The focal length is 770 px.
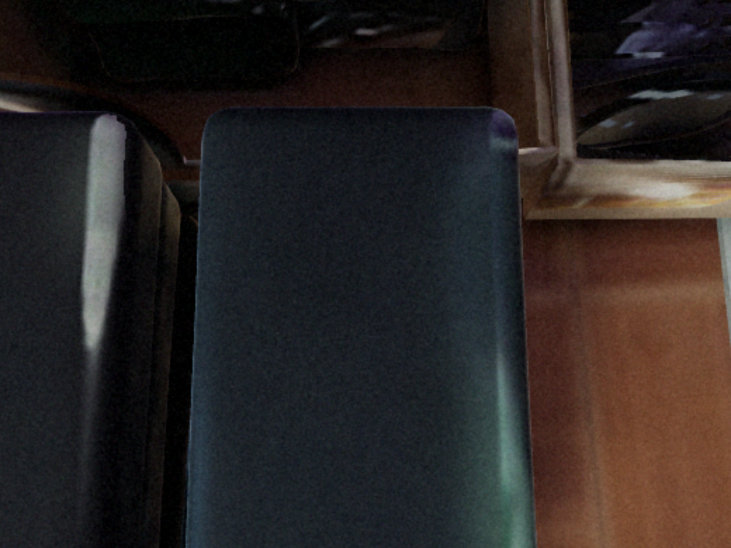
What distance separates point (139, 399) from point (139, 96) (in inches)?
6.09

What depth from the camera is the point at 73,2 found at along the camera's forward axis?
0.811 ft

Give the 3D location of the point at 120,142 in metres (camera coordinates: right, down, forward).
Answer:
(-0.055, -0.029, 0.173)

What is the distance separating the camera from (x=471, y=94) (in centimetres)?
29.6

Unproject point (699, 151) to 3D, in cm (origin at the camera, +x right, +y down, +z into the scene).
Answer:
(12.3, -4.5, 28.8)

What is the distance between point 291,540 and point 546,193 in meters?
0.149

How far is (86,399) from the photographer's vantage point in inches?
6.27

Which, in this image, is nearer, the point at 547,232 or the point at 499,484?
the point at 499,484

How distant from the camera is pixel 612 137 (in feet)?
0.917

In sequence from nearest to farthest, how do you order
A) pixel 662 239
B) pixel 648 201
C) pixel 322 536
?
pixel 322 536, pixel 648 201, pixel 662 239

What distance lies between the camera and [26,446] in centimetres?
15.7

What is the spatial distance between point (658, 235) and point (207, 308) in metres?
0.189

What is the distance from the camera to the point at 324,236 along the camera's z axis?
0.167m

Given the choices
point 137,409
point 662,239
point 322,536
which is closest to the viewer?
point 322,536

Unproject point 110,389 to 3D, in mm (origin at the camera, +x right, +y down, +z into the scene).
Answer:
(-54, 24, 162)

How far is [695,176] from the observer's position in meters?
0.240

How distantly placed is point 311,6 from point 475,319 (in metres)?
0.162

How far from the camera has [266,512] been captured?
15.4 cm

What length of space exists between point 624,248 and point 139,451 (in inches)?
7.45

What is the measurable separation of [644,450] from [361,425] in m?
0.151

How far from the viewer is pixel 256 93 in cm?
29.5

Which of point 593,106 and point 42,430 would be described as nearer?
point 42,430
